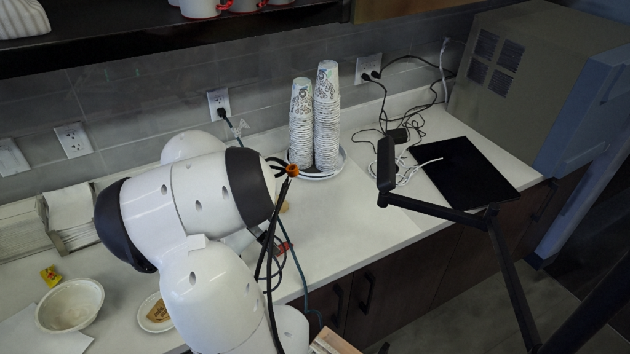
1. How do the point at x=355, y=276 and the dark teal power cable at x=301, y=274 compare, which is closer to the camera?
dark teal power cable at x=301, y=274
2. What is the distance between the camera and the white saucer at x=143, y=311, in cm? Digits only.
100.6
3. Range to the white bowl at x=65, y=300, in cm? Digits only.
102.0
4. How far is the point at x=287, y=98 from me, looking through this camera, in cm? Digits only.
143.1
